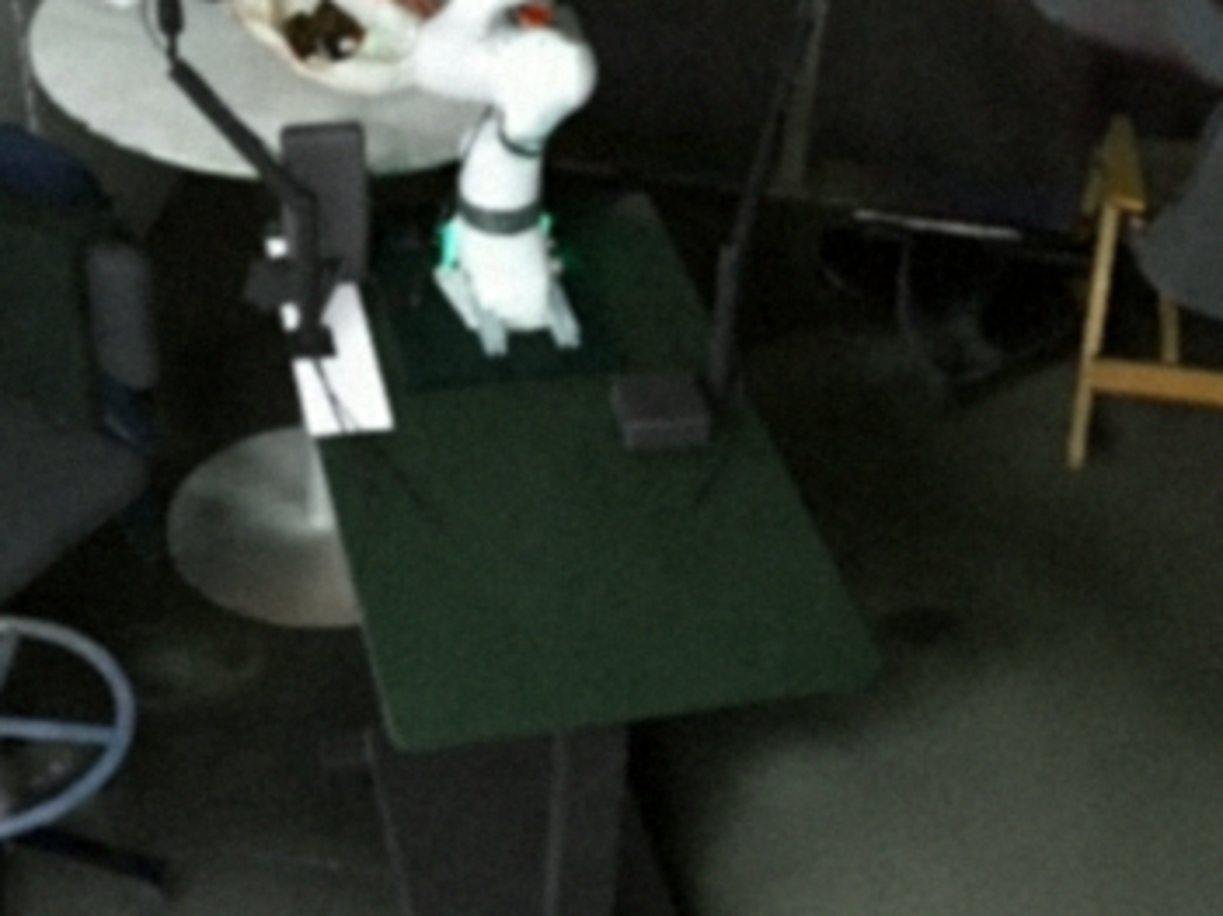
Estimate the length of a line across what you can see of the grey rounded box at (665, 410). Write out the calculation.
Physical span: about 12.1 cm
Edge pixels: (617, 415), (706, 406)
Span in the image = sqrt((706 - 617)^2 + (415 - 406)^2) = 89 px
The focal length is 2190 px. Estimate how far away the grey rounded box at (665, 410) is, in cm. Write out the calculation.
Depth = focal length * physical span / span in the image = 2190 * 12.1 / 89 = 297.7 cm
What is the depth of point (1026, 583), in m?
4.366
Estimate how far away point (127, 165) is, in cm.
491.1
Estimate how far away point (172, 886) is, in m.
3.618
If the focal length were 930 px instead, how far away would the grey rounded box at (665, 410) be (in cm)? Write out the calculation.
Depth = focal length * physical span / span in the image = 930 * 12.1 / 89 = 126.4 cm
